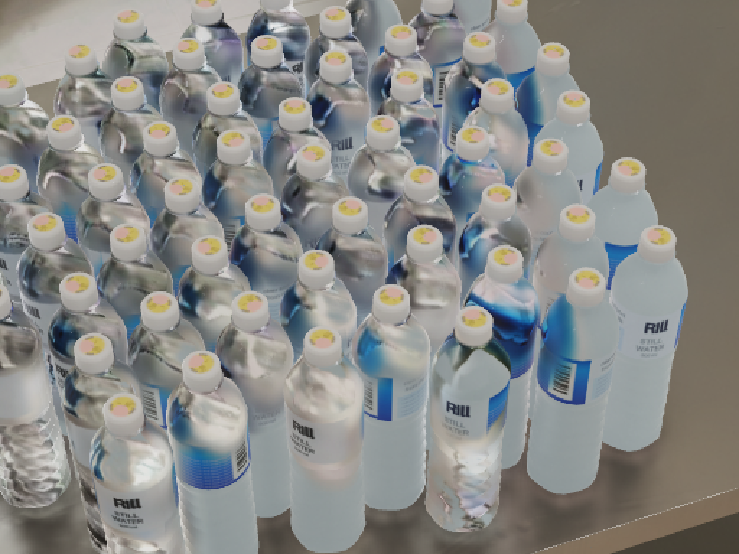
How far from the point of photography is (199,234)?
1369 mm

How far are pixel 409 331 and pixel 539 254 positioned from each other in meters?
0.150

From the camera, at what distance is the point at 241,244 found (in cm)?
135.8

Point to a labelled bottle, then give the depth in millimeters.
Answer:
(579, 358), 1305 millimeters

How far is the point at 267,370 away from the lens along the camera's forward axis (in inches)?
50.55

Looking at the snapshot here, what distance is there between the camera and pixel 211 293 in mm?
1318

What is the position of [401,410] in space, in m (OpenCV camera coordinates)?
(0.026, 0.106, 1.325)

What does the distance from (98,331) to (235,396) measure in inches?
4.98

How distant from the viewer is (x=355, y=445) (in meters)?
1.305

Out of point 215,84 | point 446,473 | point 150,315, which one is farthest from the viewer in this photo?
point 215,84

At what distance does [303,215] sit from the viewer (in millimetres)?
1399

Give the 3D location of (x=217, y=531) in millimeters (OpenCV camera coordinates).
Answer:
(-121, 203, 1331)

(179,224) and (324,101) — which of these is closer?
(179,224)

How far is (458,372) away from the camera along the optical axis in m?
1.269

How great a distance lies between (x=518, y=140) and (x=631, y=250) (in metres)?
0.145

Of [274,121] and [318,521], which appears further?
[274,121]

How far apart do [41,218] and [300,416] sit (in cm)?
26.7

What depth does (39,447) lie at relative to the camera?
1376 millimetres
